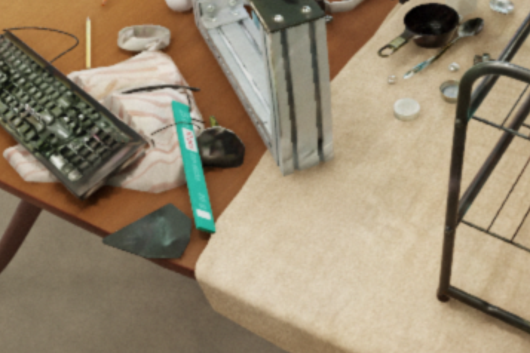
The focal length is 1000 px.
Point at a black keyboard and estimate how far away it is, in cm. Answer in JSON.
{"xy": [36, 122], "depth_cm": 158.3}
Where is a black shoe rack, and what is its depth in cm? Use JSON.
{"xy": [504, 68], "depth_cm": 98.9}
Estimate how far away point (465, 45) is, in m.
1.662
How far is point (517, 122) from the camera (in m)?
1.294
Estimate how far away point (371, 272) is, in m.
1.312
